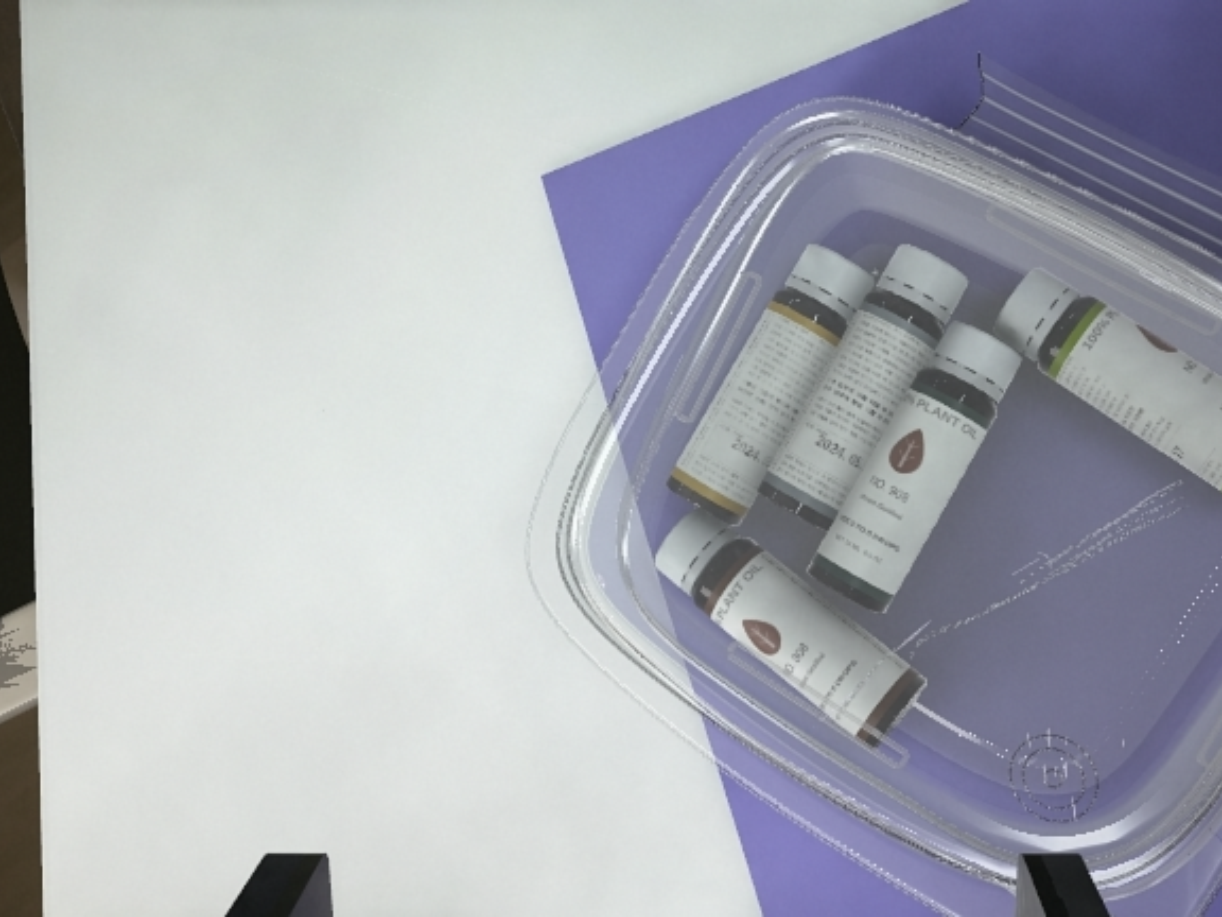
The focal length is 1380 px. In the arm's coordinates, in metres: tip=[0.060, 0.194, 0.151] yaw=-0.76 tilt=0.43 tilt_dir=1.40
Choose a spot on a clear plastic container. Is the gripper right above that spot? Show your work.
Clear plastic container: pixel (1116, 453)
Going straight down, the gripper lands at: (848, 759)
Error right in the image ~ 0.063 m
Error up in the image ~ 0.069 m
Image right, in the arm's axes = (cos(yaw), sin(yaw)) = (cos(-0.76), sin(-0.76)) = (0.725, -0.689)
Image up, in the arm's axes = (-sin(yaw), cos(yaw)) = (0.689, 0.725)
Move = error right * image right + error up * image up = 0.063 * (0.725, -0.689) + 0.069 * (0.689, 0.725) = (0.093, 0.007) m
Target = tip + move = (0.060, 0.194) + (0.093, 0.007) = (0.153, 0.201) m
Length of the move = sqrt(0.093**2 + 0.007**2) = 0.093 m
Lined up (within 0.02 m)? 0.093 >= 0.02, so no
